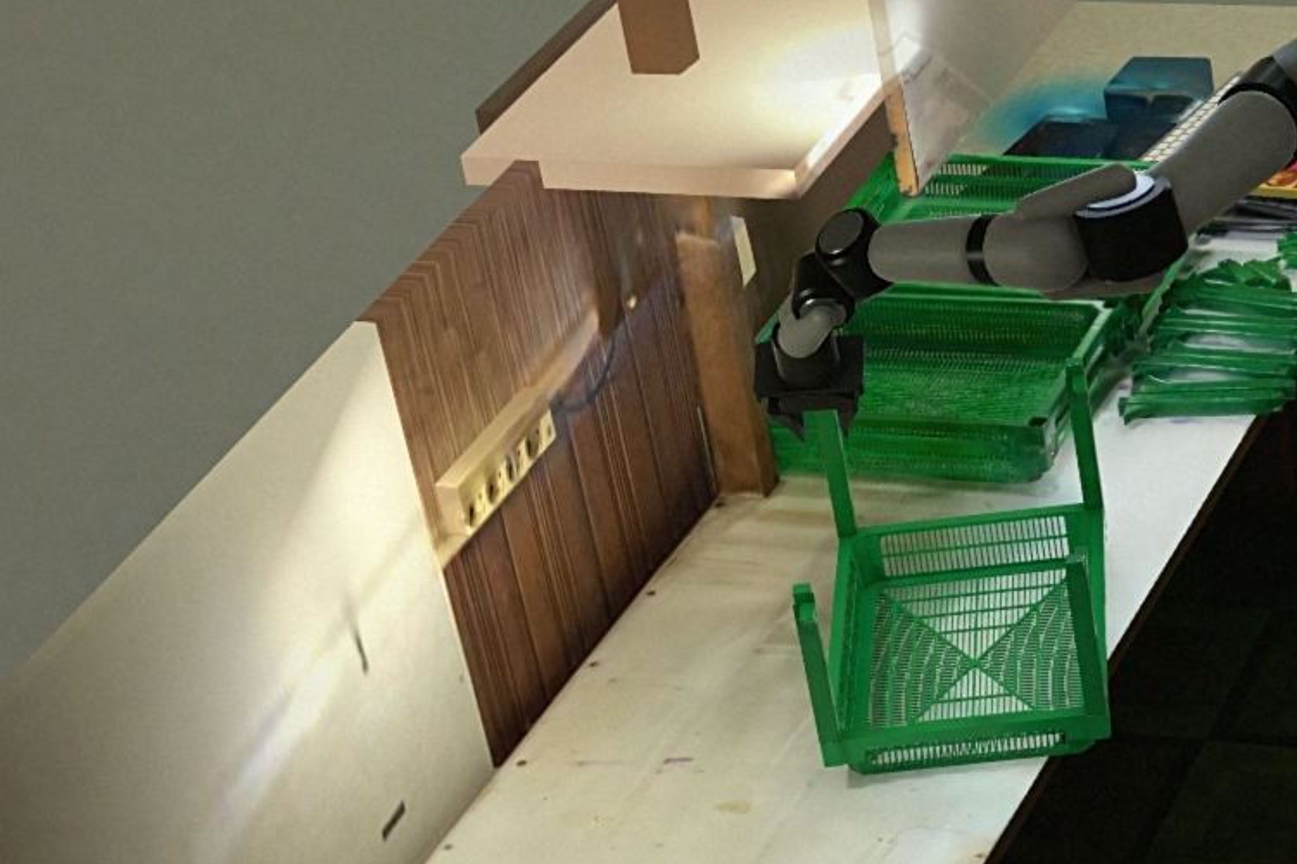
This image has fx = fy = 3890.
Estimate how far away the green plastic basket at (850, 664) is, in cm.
365.3
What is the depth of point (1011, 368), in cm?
417.1
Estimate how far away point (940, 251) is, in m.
3.38
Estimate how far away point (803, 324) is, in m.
3.51
